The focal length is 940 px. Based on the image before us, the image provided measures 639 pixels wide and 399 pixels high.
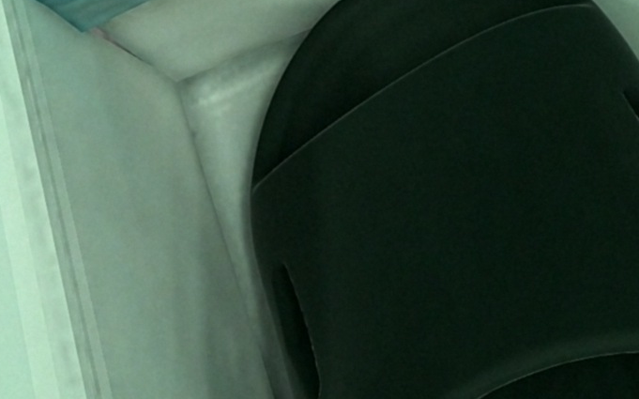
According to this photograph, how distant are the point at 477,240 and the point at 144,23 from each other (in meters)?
0.112

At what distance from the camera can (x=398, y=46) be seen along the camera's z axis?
26.3 cm

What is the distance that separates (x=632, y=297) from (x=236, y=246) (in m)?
0.133

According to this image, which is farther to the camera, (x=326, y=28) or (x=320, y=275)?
(x=326, y=28)

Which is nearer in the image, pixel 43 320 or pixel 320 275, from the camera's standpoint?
pixel 43 320

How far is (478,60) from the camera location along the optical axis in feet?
0.705

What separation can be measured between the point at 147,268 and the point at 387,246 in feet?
0.173

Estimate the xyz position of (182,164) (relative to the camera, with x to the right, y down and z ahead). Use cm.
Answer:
(-3.8, -1.0, 26.0)

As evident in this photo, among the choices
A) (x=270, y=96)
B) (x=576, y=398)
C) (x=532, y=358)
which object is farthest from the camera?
(x=270, y=96)

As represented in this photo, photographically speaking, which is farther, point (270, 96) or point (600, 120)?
point (270, 96)

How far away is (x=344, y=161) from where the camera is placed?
223 millimetres

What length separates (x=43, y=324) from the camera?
0.540 feet

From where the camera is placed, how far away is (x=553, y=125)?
19.5 cm

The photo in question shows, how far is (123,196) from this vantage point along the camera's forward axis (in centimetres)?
20.7

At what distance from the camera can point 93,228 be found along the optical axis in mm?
185

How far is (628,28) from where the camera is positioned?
252mm

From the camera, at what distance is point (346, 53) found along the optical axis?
0.267 m

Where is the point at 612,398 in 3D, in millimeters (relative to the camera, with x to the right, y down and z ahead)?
(64, 43, 210)

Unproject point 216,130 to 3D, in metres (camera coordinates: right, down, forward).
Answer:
(-0.031, -0.021, 0.280)

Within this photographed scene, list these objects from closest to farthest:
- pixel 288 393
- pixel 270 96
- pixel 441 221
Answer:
pixel 441 221 < pixel 288 393 < pixel 270 96

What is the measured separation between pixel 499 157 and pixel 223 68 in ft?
0.385

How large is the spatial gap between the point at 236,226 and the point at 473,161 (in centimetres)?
9.6

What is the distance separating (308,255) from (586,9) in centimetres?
8.8
